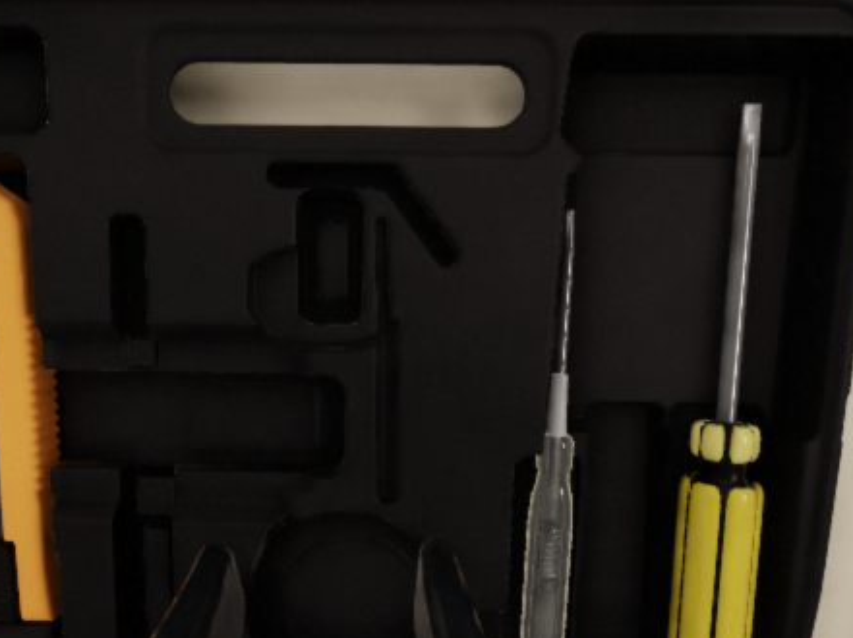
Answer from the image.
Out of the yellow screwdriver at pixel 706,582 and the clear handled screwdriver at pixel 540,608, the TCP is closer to the clear handled screwdriver.
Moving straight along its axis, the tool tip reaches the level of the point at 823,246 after eighty-one millimetres.
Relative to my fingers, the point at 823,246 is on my right.
